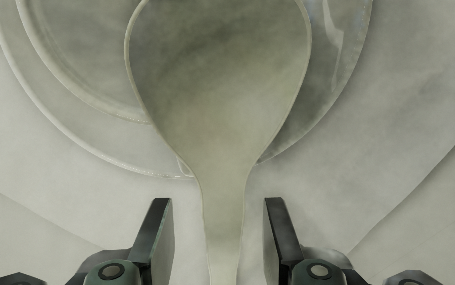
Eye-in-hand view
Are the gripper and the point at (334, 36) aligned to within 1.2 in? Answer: nope
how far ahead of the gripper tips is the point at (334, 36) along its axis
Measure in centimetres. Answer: roughly 1.1 cm
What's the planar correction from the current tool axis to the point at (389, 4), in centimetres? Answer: 6.0 cm to the right, 7.4 cm up
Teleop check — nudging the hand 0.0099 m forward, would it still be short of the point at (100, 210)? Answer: yep
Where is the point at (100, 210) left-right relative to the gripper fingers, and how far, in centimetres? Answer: 5.2 cm to the left
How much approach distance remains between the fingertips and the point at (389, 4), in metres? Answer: roughly 0.022 m
